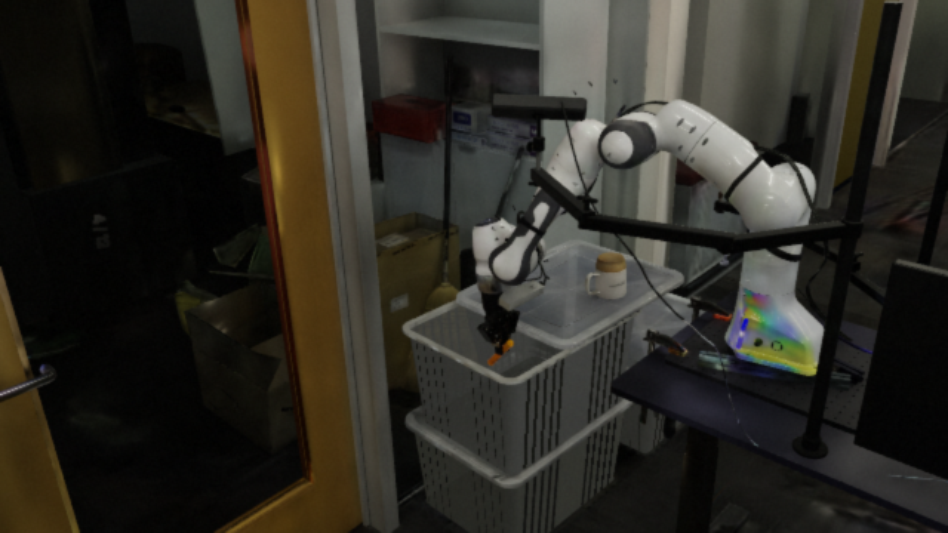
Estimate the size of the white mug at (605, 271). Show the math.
Actual size ≈ 13.1 cm
Opposite edges: (605, 253), (605, 298)
Size in pixels = 298 - 253 = 45 px
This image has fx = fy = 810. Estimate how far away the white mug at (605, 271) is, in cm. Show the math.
Depth = focal length · actual size / size in pixels = 810 · 13.1 / 45 = 235.8 cm
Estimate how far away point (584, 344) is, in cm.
212.2
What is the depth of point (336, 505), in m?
2.30
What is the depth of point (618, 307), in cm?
228.8
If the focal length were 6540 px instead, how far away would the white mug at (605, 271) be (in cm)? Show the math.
Depth = focal length · actual size / size in pixels = 6540 · 13.1 / 45 = 1903.9 cm
